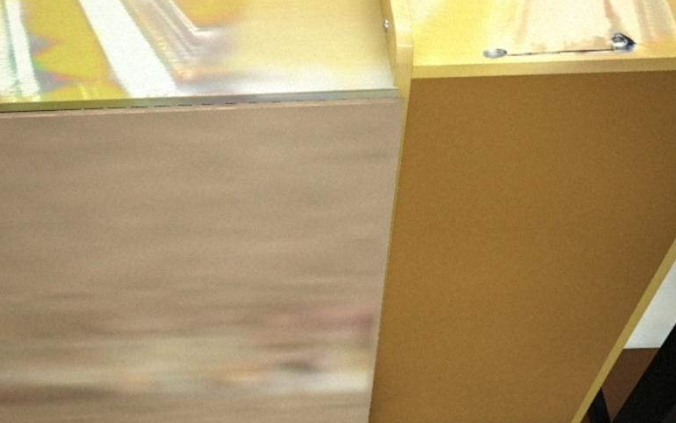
Is the point at [55, 331] farther from the camera than the point at [590, 135]? Answer in JSON.
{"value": true}
Say the depth of the point at [306, 79]. Report lengths in millimeters. Answer in JSON.
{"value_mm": 592}
The point at [252, 142] — depth (millimeters)? Answer in JSON.
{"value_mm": 611}
dist the point at [53, 384] to the point at [306, 79] (millimeters)? Answer in JSON.
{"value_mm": 491}
